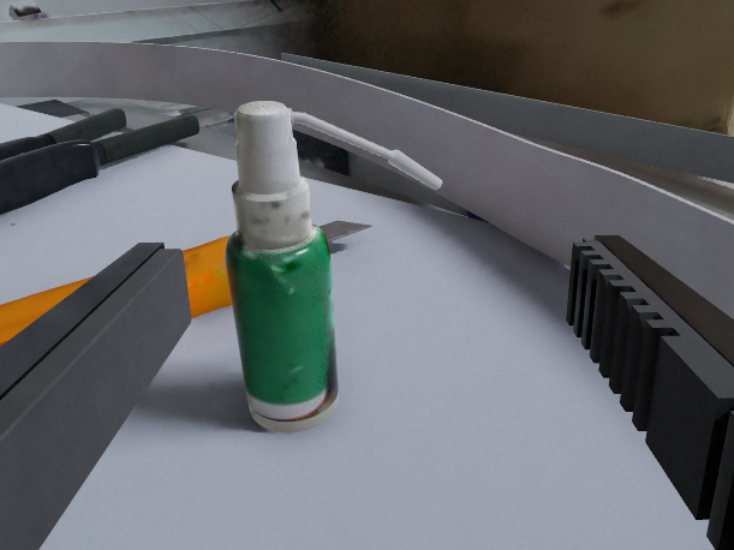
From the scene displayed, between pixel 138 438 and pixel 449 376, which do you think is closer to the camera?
pixel 138 438

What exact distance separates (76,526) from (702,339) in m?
0.176

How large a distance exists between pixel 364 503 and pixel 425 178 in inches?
3.72

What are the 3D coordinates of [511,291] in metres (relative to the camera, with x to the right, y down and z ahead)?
(0.063, 0.007, 0.291)

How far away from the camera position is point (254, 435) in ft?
0.703

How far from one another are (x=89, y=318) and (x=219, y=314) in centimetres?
21.4

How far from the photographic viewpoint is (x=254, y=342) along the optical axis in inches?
7.80

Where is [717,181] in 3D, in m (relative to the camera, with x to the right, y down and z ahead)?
(0.300, -0.080, 0.565)

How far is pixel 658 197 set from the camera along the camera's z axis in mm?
246

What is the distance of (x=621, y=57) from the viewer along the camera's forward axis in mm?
669

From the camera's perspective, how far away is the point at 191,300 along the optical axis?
274 mm

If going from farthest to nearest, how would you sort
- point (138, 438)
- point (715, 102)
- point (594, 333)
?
point (715, 102)
point (138, 438)
point (594, 333)

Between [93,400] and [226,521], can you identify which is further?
[226,521]

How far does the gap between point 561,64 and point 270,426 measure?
622 mm

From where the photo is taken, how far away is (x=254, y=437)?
0.699ft

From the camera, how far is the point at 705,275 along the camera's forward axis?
0.232m

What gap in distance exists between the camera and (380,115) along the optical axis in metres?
0.434
